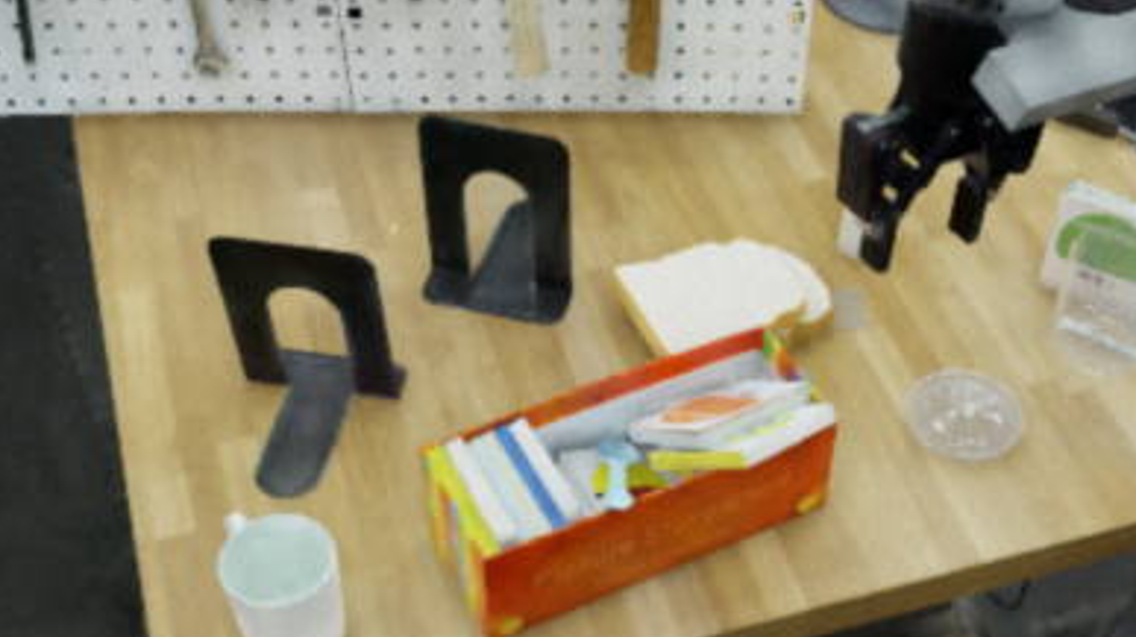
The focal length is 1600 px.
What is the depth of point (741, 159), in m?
1.42
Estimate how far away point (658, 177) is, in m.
1.40
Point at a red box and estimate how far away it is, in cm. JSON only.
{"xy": [612, 562], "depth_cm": 107.9}
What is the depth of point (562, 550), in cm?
104.0
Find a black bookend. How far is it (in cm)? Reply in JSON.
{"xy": [245, 280], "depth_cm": 112.8}
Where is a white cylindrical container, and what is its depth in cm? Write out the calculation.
Position in the image: (274, 582)
Edges: (226, 592), (339, 592)
Span in the image = 339 - 226 = 113 px
Actual span ~ 7.0 cm
Depth = focal length * actual span / span in the image = 1600 * 7.0 / 113 = 99.1 cm
